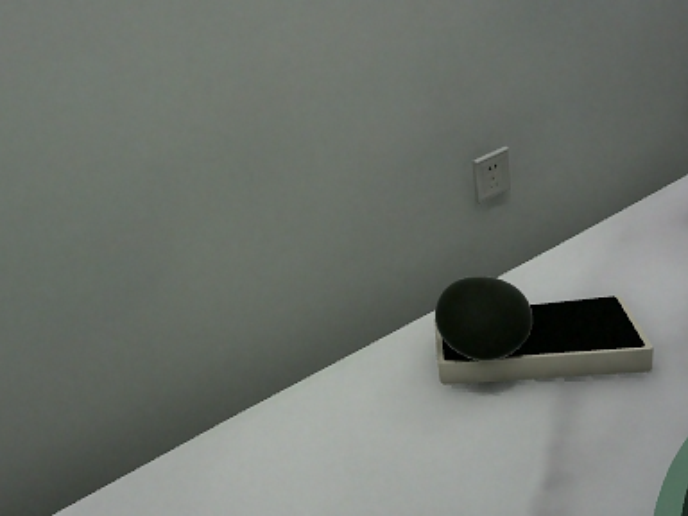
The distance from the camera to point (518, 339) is thirty-six centimetres.
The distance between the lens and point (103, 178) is one hundred eleven centimetres.
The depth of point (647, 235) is forty-seven centimetres.
